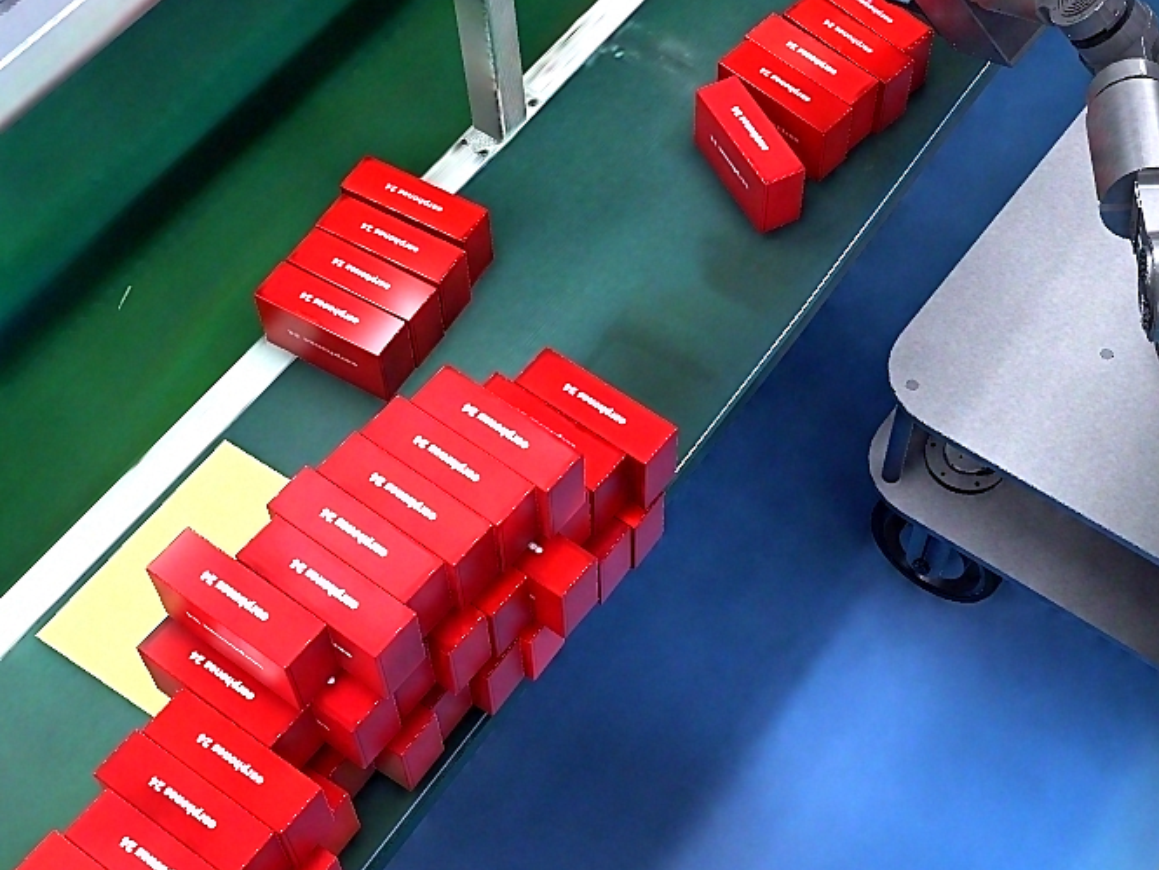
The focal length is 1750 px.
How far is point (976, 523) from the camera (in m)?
1.792
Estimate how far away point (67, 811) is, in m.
1.256
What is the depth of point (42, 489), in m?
1.398
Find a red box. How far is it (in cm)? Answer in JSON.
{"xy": [436, 213], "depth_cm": 145.4}
